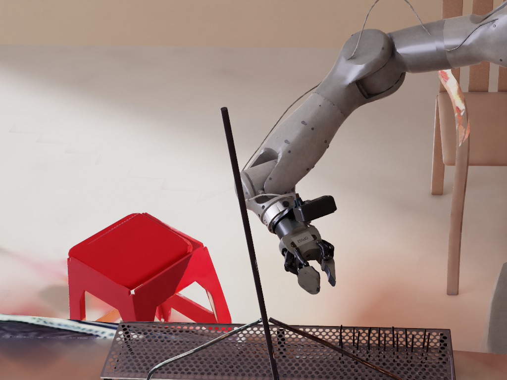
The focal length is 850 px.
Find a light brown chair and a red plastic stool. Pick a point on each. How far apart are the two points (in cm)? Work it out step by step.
Light brown chair: pixel (459, 131), depth ≈ 226.6 cm
Red plastic stool: pixel (170, 253), depth ≈ 207.4 cm
Gap across the image ≈ 80.9 cm
Depth gap = 226.6 − 207.4 = 19.2 cm
Distance = √(gap across the image² + depth gap²) = √(80.9² + 19.2²) = 83.1 cm
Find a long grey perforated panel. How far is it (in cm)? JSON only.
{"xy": [302, 367], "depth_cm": 147.6}
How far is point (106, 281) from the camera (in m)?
2.014
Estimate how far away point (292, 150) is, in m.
1.577
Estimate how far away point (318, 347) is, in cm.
151.5
